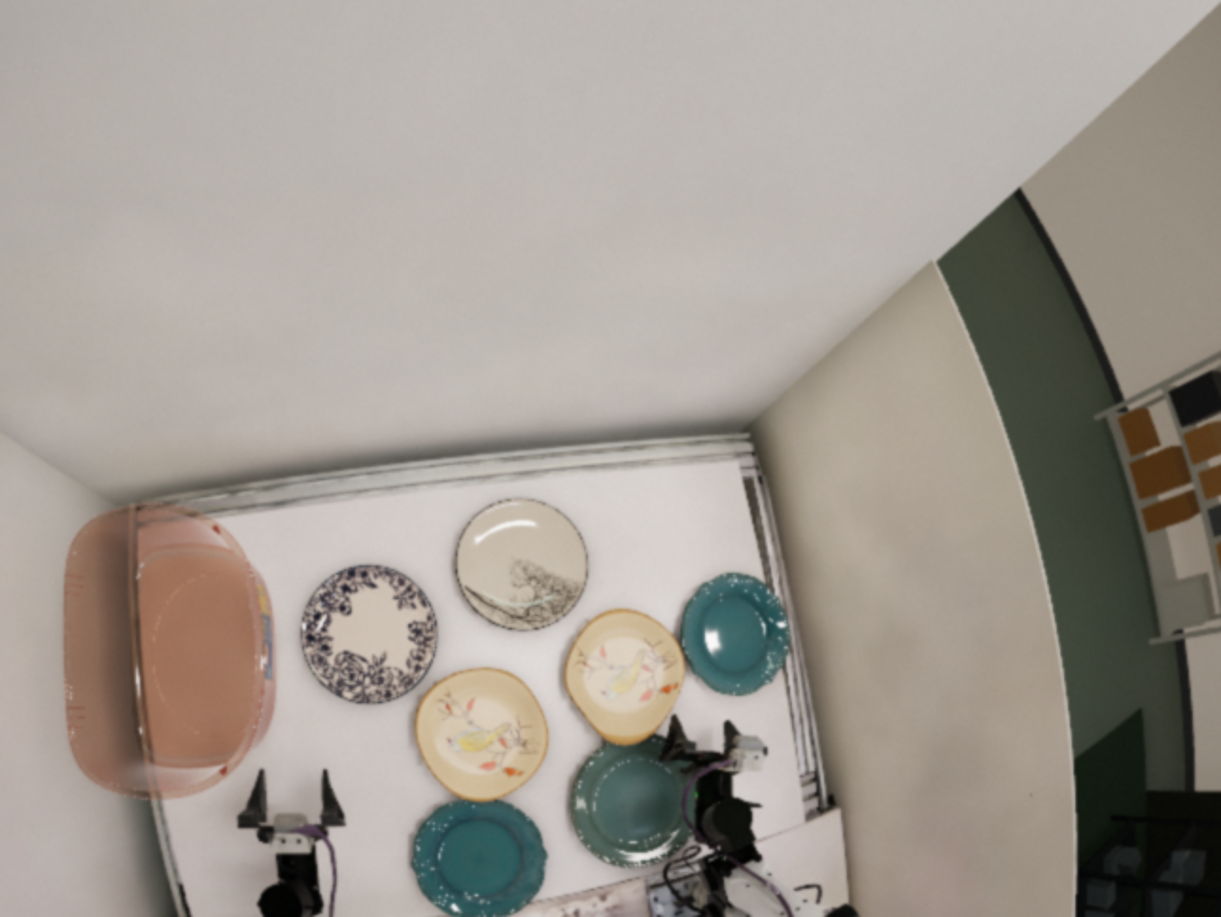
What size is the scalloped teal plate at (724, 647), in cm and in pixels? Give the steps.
Physical span ≈ 21.2 cm
Edges: (735, 573), (735, 695)
Span in pixels = 695 - 573 = 122 px
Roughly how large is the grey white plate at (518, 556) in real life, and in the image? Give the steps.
Physical span ≈ 21.5 cm
Edges: (521, 499), (521, 631)
Span in pixels = 631 - 499 = 132 px
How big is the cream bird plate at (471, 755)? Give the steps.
Physical span ≈ 20.4 cm
Edges: (448, 676), (516, 790)
Span in pixels = √((516 - 448)² + (790 - 676)²) = 133 px
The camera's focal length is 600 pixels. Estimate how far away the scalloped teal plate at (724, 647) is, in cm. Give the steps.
Depth = focal length · physical span / span in pixels = 600 · 21.2 / 122 = 104.3 cm
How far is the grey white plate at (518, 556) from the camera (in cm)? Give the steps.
Depth = focal length · physical span / span in pixels = 600 · 21.5 / 132 = 97.7 cm
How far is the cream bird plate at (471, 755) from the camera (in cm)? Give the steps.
Depth = focal length · physical span / span in pixels = 600 · 20.4 / 133 = 92.0 cm
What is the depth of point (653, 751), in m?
0.94
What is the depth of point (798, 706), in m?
1.06
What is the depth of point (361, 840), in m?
0.82
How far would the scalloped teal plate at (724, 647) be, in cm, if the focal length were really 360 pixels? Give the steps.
Depth = focal length · physical span / span in pixels = 360 · 21.2 / 122 = 62.6 cm
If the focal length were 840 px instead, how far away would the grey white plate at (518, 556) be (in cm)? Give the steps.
Depth = focal length · physical span / span in pixels = 840 · 21.5 / 132 = 136.8 cm
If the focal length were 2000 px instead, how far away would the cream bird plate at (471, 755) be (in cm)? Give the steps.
Depth = focal length · physical span / span in pixels = 2000 · 20.4 / 133 = 306.8 cm
